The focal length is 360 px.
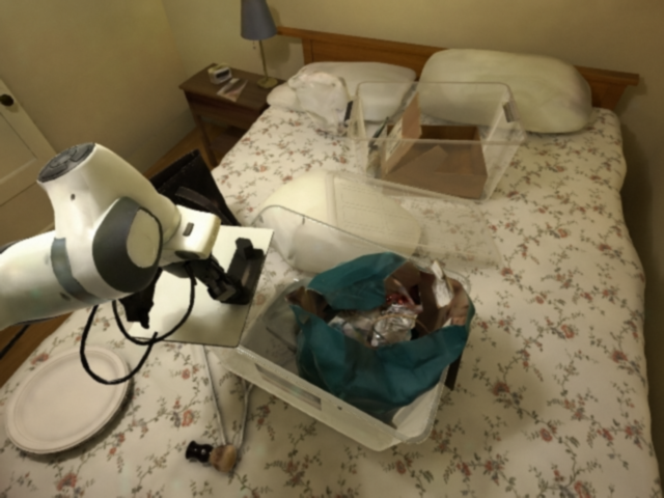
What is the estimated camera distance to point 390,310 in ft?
2.374

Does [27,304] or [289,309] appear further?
[289,309]

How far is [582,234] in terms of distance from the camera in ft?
3.731

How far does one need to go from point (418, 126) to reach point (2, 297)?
3.594 ft

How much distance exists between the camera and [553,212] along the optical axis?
120.6 centimetres

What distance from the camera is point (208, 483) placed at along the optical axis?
771 mm

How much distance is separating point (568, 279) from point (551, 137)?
0.735m

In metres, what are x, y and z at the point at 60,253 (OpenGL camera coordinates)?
(-0.275, -0.005, -0.369)

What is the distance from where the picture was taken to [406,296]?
2.401ft

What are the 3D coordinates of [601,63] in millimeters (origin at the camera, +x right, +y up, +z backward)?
(1174, 807, -1586)

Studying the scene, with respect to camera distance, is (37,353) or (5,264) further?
(37,353)

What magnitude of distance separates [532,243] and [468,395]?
54.2 centimetres

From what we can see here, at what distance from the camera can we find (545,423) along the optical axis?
0.808m

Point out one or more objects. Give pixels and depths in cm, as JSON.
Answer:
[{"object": "paper plate", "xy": [53, 388], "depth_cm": 87.8}, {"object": "shaving brush", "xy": [214, 457], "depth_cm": 77.9}, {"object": "white plastic bag", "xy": [328, 102], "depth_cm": 140.1}, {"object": "bedside lamp", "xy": [266, 27], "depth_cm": 190.6}, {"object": "teal bag", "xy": [393, 343], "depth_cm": 66.8}, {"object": "clear crate lid", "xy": [414, 219], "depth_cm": 109.9}]

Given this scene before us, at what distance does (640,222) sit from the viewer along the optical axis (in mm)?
1599

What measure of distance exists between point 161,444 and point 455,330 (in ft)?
2.286

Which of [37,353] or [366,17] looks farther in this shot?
[366,17]

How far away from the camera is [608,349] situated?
905 millimetres
